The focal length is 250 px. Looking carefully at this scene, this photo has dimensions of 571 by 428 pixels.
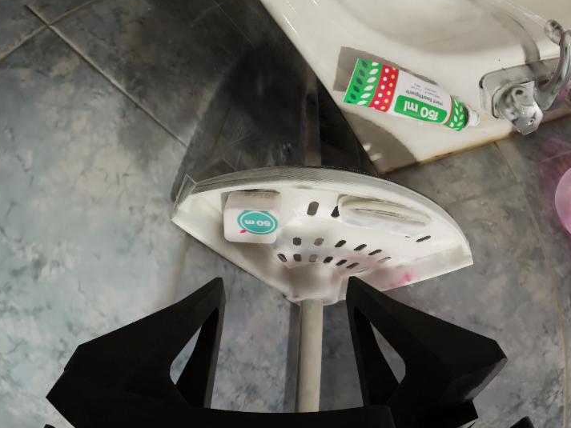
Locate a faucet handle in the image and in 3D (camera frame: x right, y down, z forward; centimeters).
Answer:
(523, 112), at (23.5, -9.9, 15.8)

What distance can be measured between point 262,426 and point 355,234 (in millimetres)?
193

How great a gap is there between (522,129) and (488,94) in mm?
54

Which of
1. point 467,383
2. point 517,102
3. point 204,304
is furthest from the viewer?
point 517,102

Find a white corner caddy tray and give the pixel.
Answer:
[448, 257]

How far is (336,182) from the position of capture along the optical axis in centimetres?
16.6

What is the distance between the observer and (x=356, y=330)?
0.097 metres

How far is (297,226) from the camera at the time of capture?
210mm

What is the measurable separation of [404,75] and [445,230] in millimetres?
146

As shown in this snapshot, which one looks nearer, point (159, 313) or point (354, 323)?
point (159, 313)

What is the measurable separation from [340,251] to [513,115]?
235 mm

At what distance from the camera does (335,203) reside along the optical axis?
185 mm

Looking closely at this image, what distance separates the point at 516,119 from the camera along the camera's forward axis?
0.558 ft

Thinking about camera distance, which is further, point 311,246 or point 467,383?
point 311,246

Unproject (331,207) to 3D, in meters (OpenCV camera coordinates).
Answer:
(0.034, -0.005, 0.188)

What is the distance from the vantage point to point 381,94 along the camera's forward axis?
0.654 feet

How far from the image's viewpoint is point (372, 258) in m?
0.245

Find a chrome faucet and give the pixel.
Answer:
(531, 77)

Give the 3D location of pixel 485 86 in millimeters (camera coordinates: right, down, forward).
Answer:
(219, -138, 192)

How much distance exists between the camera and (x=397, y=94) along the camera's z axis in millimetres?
201

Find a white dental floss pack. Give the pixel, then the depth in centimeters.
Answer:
[243,218], 17.3 centimeters
